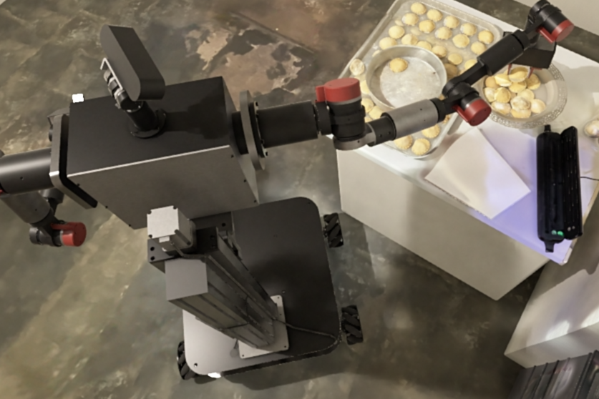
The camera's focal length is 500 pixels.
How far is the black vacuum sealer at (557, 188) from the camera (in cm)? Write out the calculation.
Physical size ≈ 11.8 cm
Edge pixels: (536, 188), (580, 188)
Size in the image = 580 − 536 = 44 px
Depth = focal length × physical size ÷ size in the image = 500 × 11.8 ÷ 44 = 134.1 cm
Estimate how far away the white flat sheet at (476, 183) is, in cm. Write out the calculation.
Physical size ≈ 24.1 cm
Edge pixels: (447, 149), (501, 211)
Size in the image = √((501 − 447)² + (211 − 149)²) = 82 px
Depth = focal length × physical size ÷ size in the image = 500 × 24.1 ÷ 82 = 147.0 cm
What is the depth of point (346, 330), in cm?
197.6
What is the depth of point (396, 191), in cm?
171.9
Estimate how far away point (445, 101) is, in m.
1.147
